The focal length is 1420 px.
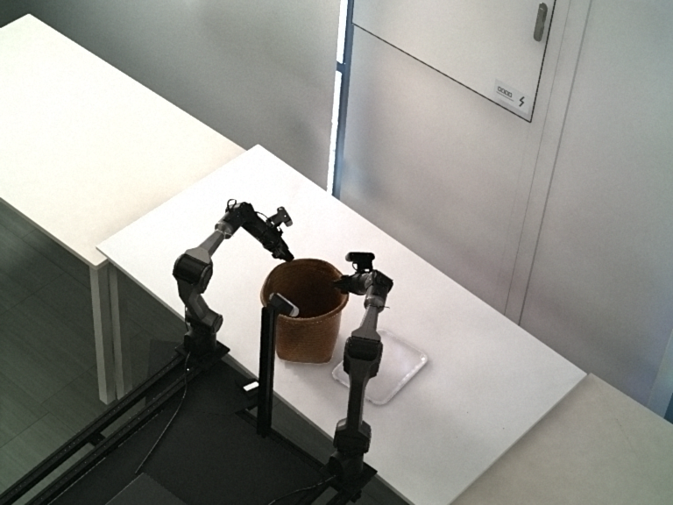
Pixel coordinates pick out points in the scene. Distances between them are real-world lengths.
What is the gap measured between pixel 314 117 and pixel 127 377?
1.18 metres

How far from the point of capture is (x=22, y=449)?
489.1 cm

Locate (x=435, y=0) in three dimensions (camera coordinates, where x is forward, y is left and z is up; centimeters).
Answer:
(455.5, -31.8, 80.6)

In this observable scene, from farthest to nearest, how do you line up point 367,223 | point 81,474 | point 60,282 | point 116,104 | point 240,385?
1. point 60,282
2. point 116,104
3. point 367,223
4. point 240,385
5. point 81,474

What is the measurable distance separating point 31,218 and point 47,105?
0.59 meters

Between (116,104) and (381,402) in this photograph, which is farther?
(116,104)

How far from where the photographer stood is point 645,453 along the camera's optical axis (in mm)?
4113

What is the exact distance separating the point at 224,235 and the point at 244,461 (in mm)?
638

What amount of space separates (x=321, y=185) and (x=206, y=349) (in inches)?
55.78

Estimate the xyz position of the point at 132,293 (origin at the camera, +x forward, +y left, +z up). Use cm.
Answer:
(545.5, 78.1, -15.6)

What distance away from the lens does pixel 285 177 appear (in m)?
4.86

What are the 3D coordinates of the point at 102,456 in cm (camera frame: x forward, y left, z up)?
(397.5, 65.2, -56.9)

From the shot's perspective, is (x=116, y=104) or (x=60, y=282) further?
(x=60, y=282)

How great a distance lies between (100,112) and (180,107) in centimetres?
80.7

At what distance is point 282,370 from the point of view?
4.23 m

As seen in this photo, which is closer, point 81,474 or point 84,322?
point 81,474

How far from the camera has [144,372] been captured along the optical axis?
16.979 feet

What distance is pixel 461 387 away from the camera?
13.886 feet

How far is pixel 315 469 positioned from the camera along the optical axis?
4.00 meters

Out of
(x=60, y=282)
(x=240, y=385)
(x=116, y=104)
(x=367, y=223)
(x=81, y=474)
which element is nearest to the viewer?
(x=81, y=474)

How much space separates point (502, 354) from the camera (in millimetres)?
4337

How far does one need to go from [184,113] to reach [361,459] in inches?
67.28

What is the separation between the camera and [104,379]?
4959 mm
